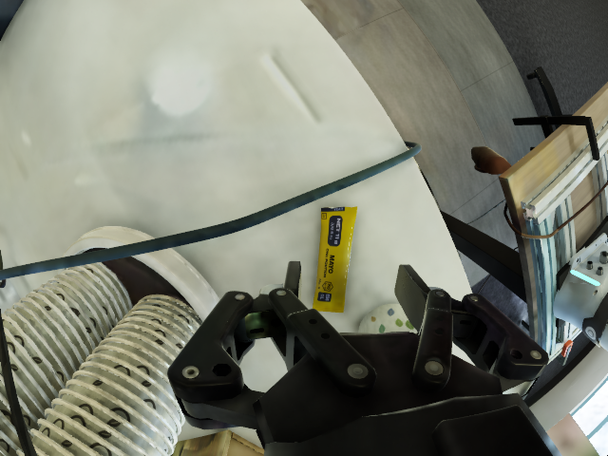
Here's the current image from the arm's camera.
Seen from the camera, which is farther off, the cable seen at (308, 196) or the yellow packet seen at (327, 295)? the yellow packet
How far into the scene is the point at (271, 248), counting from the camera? about 22.5 cm
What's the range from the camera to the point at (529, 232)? about 34.8 cm
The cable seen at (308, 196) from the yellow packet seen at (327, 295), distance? about 12.0 cm
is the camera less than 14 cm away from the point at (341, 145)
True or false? false
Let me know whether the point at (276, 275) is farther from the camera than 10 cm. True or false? true
